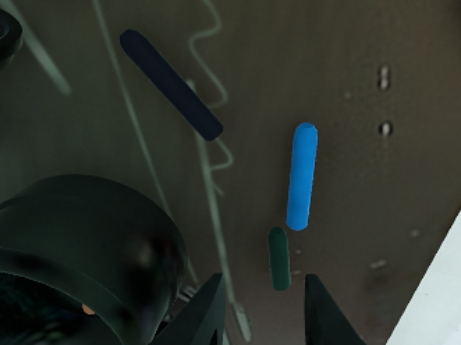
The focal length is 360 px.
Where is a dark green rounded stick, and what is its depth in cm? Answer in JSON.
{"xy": [282, 281], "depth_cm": 12.0}
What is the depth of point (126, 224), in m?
0.102
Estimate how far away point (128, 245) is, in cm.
9.9
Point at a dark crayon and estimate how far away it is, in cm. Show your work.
Pixel: (176, 88)
Opposite edges: (123, 32), (218, 136)
Size in the image = sqrt((218 - 123)^2 + (136 - 32)^2) = 141 px
Physical size: about 3.4 cm
Distance = focal length * physical size / size in the image = 360 * 3.4 / 141 = 8.7 cm
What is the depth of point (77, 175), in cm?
10.9
